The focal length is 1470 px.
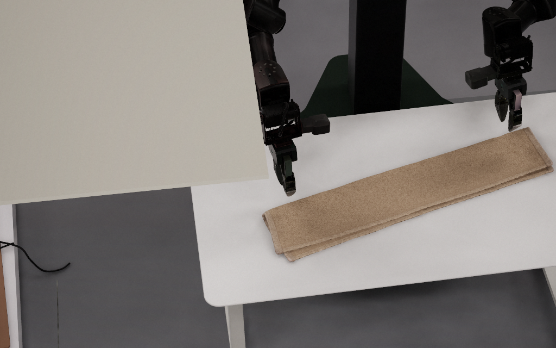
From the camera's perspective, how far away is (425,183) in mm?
3914

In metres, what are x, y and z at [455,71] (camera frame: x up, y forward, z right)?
(0.371, 5.309, 0.642)

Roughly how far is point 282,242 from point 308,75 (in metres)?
1.618

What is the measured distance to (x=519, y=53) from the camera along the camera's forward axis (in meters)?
3.791

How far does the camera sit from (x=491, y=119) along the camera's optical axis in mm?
4074

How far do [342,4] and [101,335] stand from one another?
5.566 ft

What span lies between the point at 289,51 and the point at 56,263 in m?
1.234

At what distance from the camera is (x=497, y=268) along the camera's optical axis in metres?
3.731

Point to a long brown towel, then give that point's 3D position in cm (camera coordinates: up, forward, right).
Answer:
[288, 228], at (-14.1, 382.0, 2.8)

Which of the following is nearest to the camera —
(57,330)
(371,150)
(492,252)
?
(492,252)

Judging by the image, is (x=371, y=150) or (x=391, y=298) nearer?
(x=371, y=150)

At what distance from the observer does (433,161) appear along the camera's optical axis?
396.0 cm

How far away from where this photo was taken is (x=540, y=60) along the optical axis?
5340 millimetres

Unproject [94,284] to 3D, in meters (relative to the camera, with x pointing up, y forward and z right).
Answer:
(-0.355, 4.708, -0.590)

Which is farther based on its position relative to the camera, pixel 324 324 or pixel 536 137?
pixel 324 324

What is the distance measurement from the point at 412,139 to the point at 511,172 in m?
0.288

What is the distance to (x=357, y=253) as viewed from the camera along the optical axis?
3774 mm

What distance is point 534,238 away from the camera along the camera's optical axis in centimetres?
379.2
